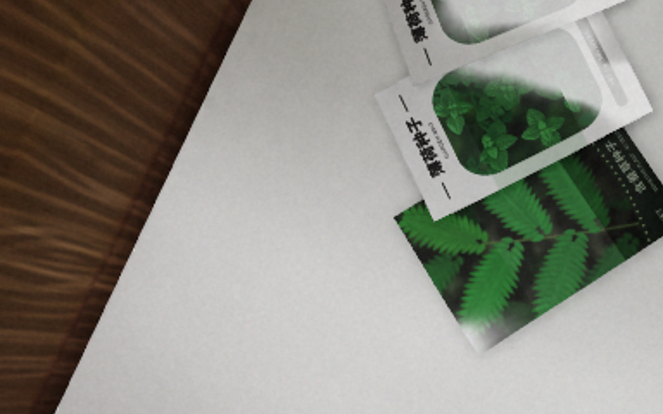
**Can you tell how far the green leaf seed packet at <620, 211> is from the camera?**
about 88.6 cm

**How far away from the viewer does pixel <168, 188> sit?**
about 96.5 cm

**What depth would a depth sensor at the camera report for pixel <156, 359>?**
about 94.7 cm

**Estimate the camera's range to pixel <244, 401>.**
about 92.8 cm

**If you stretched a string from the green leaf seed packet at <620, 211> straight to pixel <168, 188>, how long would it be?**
about 33.4 cm

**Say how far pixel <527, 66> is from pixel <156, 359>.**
about 34.5 cm

